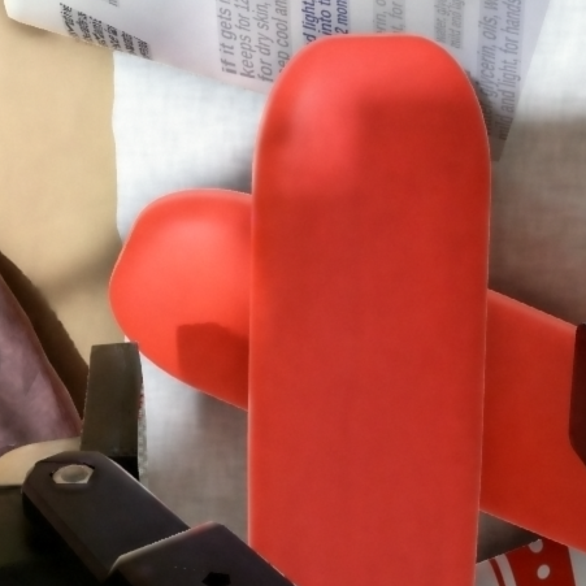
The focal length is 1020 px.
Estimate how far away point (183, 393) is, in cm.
21.5
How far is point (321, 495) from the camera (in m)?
0.176
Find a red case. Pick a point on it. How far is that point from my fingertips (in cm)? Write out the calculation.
Where the fingertips would meet: at (347, 372), depth ≈ 16.8 cm
Red case: at (386, 394), depth ≈ 17.1 cm
Forward = object depth − fingertip depth = 17.1 − 16.8 = 0.3 cm
Right of the fingertips ≈ 0.7 cm
Down from the fingertips ≈ 0.4 cm
Straight-line distance = √(forward² + right² + down²) = √(0.3² + 0.7² + 0.4²) = 0.9 cm
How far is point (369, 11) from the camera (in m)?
0.180
